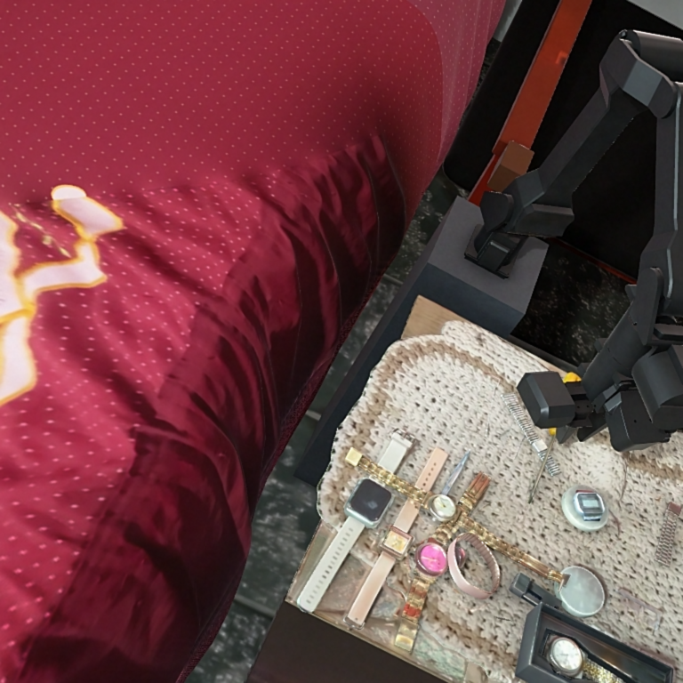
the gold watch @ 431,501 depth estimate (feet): 4.2
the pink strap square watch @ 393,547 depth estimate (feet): 4.1
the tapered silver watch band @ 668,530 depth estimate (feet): 4.5
